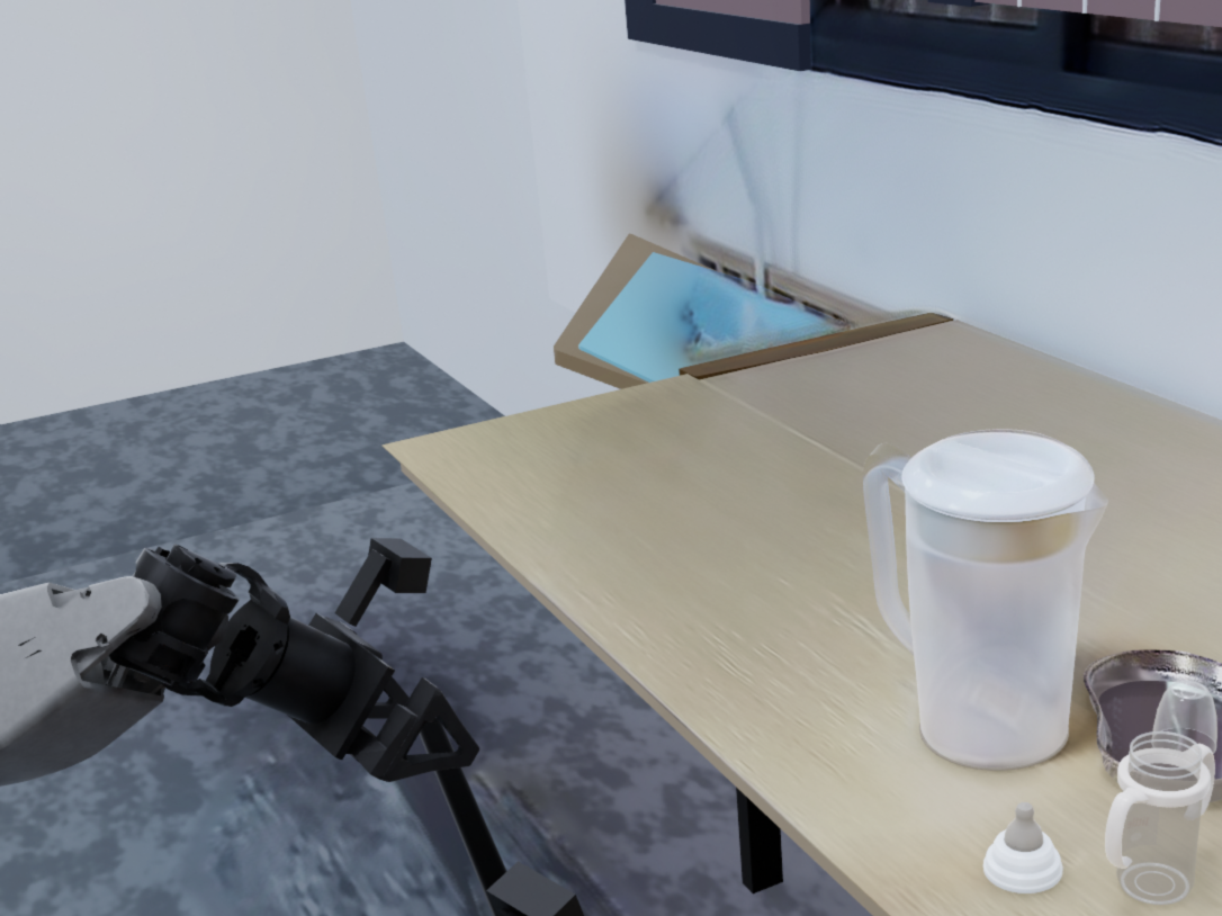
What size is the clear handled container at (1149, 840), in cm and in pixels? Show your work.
Physical size ≈ 10.9 cm
Edge pixels: (1141, 901), (1173, 732)
Size in pixels = √((1173 − 1141)² + (901 − 732)²) = 172 px
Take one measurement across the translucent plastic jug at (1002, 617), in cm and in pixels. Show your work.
Physical size ≈ 16.0 cm
Edge pixels: (875, 596), (1077, 630)
Size in pixels = √((1077 − 875)² + (630 − 596)²) = 205 px
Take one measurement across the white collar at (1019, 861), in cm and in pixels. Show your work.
Physical size ≈ 5.0 cm
Edge pixels: (983, 859), (1062, 864)
Size in pixels = √((1062 − 983)² + (864 − 859)²) = 79 px
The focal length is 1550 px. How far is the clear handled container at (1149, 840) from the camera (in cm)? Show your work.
Depth = focal length × physical size / size in pixels = 1550 × 10.9 / 172 = 98.2 cm
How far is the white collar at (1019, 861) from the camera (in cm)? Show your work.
Depth = focal length × physical size / size in pixels = 1550 × 5.0 / 79 = 98.1 cm
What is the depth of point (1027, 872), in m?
1.00
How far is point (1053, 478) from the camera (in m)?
1.06
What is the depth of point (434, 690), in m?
0.98
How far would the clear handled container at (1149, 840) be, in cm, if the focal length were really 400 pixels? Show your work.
Depth = focal length × physical size / size in pixels = 400 × 10.9 / 172 = 25.3 cm
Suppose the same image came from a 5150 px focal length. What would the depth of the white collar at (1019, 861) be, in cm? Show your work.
Depth = focal length × physical size / size in pixels = 5150 × 5.0 / 79 = 325.9 cm
